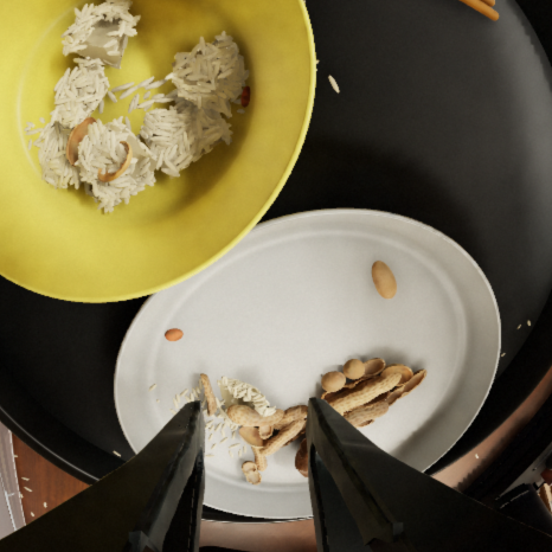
Is distance camera to the spot at (494, 116) smaller than 0.09 m?
a: No b: Yes
a
Tell me how far into the scene the spot at (299, 190) sits, measured from the camera.
a: 0.129 m b: 0.310 m c: 0.083 m d: 0.200 m
a
Report the depth value at the spot at (468, 18).
a: 0.154 m b: 0.222 m c: 0.106 m
c
For this image, is the camera closer to the spot at (181, 278) or not, when compared with the spot at (268, 526)?
a: No b: Yes
b
If I'm looking through this camera, how far away is the spot at (477, 158)?
a: 0.014 m b: 0.062 m c: 0.029 m d: 0.131 m
d
